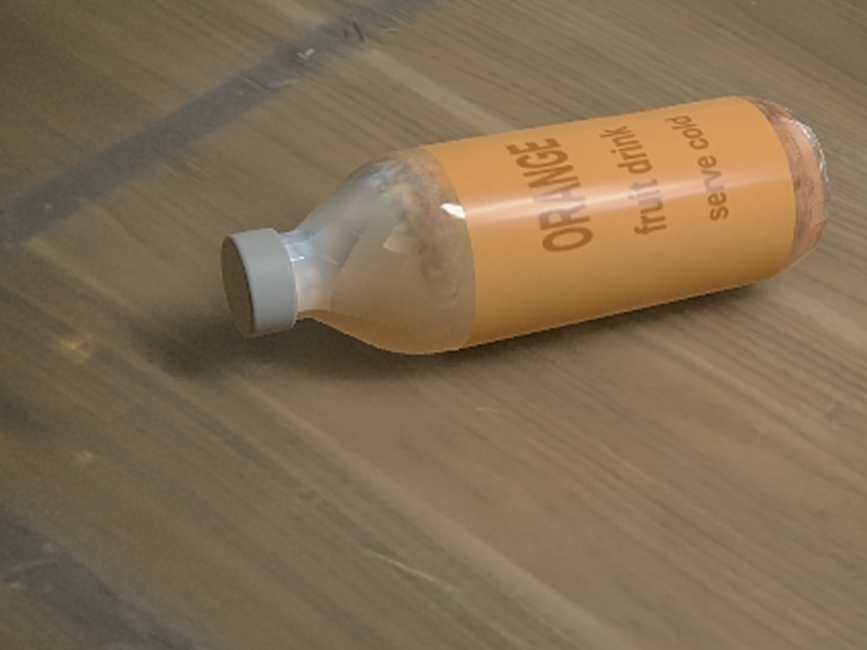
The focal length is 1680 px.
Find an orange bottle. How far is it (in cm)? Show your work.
Location: (594, 206)
Opposite edges: (294, 275), (825, 172)
Span in the image = sqrt((825 - 294)**2 + (275 - 172)**2) = 541 px
Actual span ~ 18.8 cm
Distance = focal length * actual span / span in the image = 1680 * 18.8 / 541 = 58.4 cm
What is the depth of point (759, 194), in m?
0.579
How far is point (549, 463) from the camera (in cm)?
54.5
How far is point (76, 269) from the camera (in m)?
0.570
